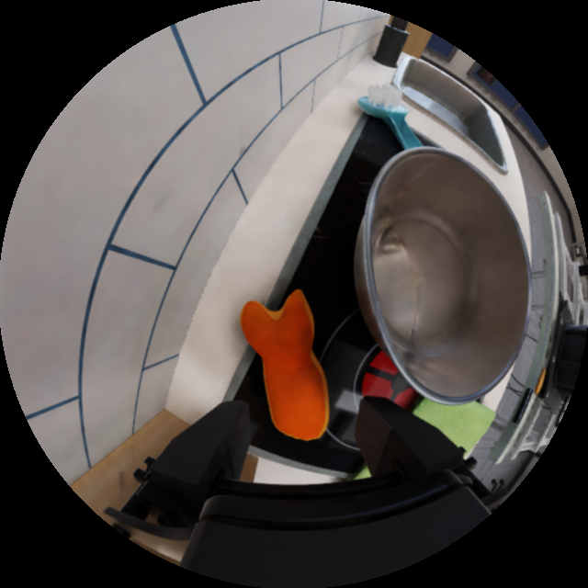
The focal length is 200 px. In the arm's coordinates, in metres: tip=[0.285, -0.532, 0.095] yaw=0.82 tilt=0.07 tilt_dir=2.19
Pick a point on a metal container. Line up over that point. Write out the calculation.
Metal container: at (455, 344)
Spot straight below the gripper: (303, 416)
Gap right in the image ≈ 0.096 m
Gap up in the image ≈ 0.025 m
Image right, in the arm's axes = (cos(yaw), sin(yaw)) = (cos(0.82), sin(0.82)) = (0.682, 0.731)
Image up, in the arm's axes = (-sin(yaw), cos(yaw)) = (-0.731, 0.682)
Move = gap right * image right + gap up * image up = 0.096 * (0.682, 0.731) + 0.025 * (-0.731, 0.682) = (0.047, 0.087) m
Goal = tip + move = (0.285, -0.532) + (0.047, 0.087) = (0.332, -0.445) m
Distance to move = sqrt(0.047^2 + 0.087^2) = 0.099 m
Lined up before moving (within 0.02 m)? 0.099 >= 0.02, so no
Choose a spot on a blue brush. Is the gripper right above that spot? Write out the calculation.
Blue brush: at (389, 97)
Spot straight below the gripper: (303, 416)
Gap right in the image ≈ 0.063 m
Gap up in the image ≈ 0.197 m
Image right, in the arm's axes = (cos(yaw), sin(yaw)) = (cos(0.82), sin(0.82)) = (0.682, 0.731)
Image up, in the arm's axes = (-sin(yaw), cos(yaw)) = (-0.731, 0.682)
Move = gap right * image right + gap up * image up = 0.063 * (0.682, 0.731) + 0.197 * (-0.731, 0.682) = (-0.101, 0.180) m
Goal = tip + move = (0.285, -0.532) + (-0.101, 0.180) = (0.184, -0.352) m
Distance to move = sqrt((-0.101)^2 + 0.180^2) = 0.206 m
Lined up (within 0.02 m)? 0.206 >= 0.02, so no
